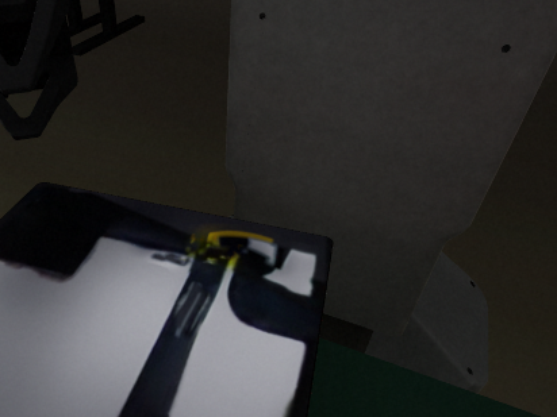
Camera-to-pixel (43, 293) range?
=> 167 mm
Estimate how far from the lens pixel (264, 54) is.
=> 308 mm
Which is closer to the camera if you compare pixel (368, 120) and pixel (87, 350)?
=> pixel (87, 350)
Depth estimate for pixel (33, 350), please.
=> 146 mm
